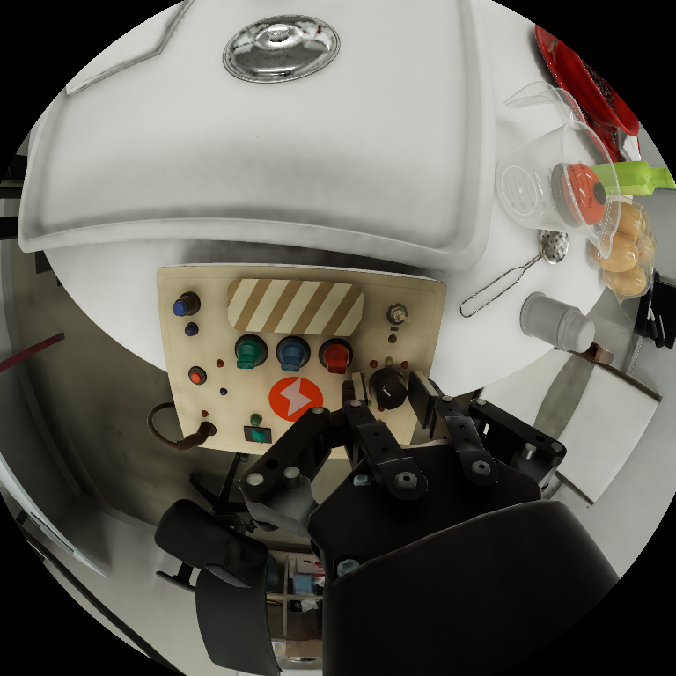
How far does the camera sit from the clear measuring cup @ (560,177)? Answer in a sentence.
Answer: The depth of the clear measuring cup @ (560,177) is 8.6 cm.
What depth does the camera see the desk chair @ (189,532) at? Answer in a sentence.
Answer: The desk chair @ (189,532) sits 74.3 cm from the camera.
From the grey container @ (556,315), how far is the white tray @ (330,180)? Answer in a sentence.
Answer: The segment joining the grey container @ (556,315) and the white tray @ (330,180) has a length of 20.5 cm.
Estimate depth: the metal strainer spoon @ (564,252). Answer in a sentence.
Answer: The z-distance from the camera to the metal strainer spoon @ (564,252) is 17.2 cm.
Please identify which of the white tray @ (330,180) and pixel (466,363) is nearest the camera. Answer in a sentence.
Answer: Between pixel (466,363) and the white tray @ (330,180), the nearer to the camera turns out to be the white tray @ (330,180).
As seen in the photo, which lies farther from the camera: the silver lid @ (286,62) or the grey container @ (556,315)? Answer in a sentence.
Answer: In terms of distance to the camera, between the silver lid @ (286,62) and the grey container @ (556,315) the larger belongs to the grey container.
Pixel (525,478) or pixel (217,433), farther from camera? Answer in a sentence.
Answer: Between pixel (525,478) and pixel (217,433), the greater distance from the camera belongs to pixel (217,433).
